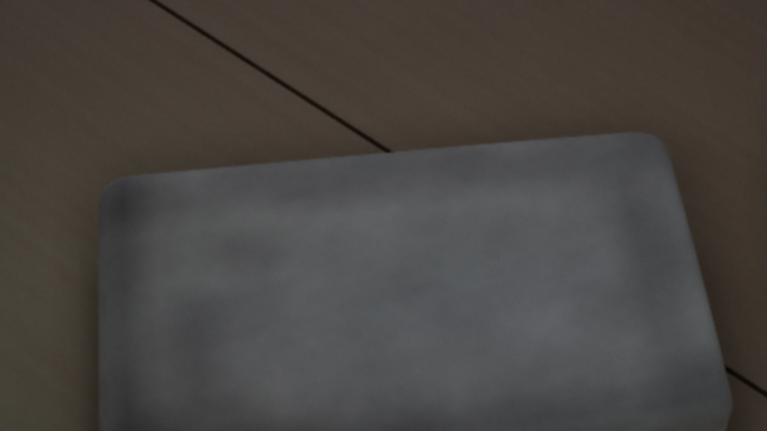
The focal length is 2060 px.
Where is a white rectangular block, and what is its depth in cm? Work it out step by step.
Pixel: (579, 323)
Opposite edges: (98, 360), (708, 299)
Span in the image = sqrt((708 - 98)^2 + (360 - 299)^2) = 613 px
Physical span: about 9.7 cm
Distance = focal length * physical span / span in the image = 2060 * 9.7 / 613 = 32.6 cm
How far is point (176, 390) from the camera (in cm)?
31.8
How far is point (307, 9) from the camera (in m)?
0.401
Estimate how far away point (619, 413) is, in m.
0.316
